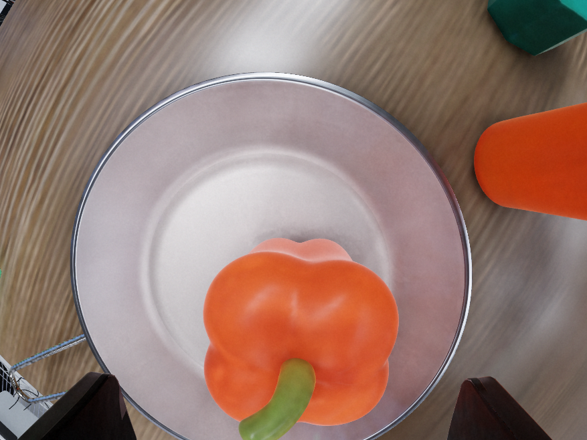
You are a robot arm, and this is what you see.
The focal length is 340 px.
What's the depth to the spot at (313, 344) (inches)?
2.5
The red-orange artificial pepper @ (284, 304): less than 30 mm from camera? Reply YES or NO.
NO
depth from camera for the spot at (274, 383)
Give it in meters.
0.067
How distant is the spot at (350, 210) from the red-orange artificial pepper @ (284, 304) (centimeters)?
6.2
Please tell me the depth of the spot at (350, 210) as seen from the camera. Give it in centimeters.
12.0
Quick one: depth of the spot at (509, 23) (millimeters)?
102
